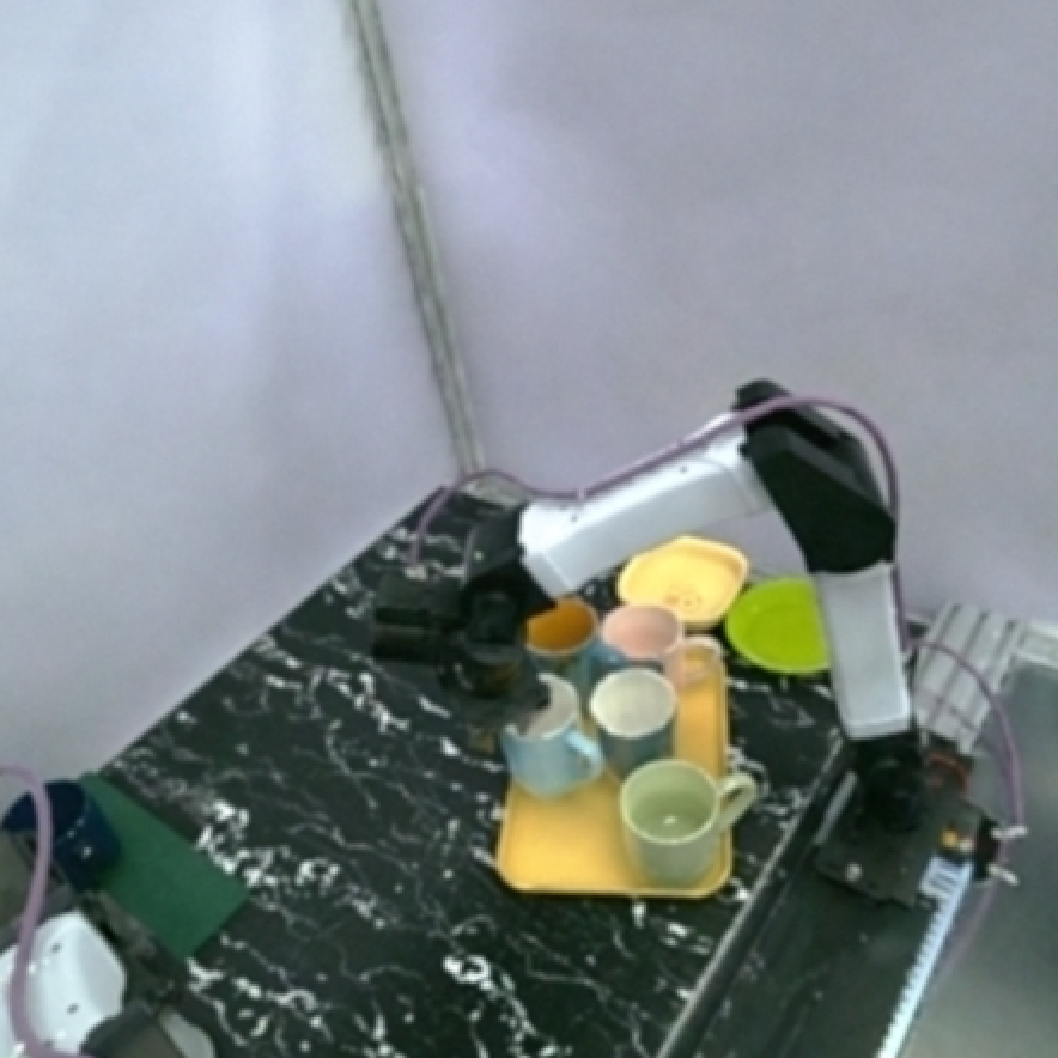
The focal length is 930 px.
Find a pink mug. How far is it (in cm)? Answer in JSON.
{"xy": [649, 625], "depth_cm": 105.0}
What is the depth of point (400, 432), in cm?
139.6
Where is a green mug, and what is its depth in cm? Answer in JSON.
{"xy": [659, 795], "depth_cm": 89.2}
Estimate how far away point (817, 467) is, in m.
0.590
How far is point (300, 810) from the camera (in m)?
0.994
